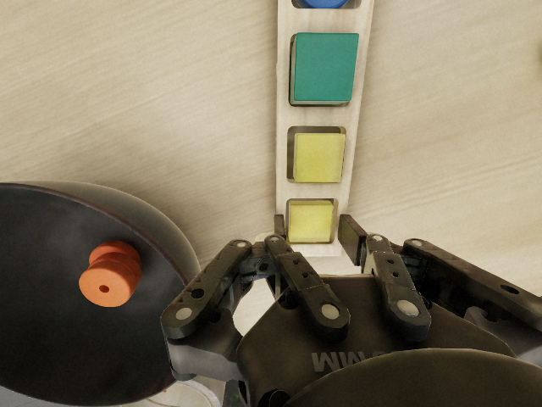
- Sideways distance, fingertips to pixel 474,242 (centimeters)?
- right 15.0cm
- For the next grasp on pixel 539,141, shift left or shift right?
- right
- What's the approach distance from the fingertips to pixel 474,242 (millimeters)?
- about 13mm
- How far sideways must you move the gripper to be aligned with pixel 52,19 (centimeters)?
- left 16.6cm
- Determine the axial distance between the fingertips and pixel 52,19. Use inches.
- about 0.5in
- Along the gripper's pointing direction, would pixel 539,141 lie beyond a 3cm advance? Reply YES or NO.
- NO
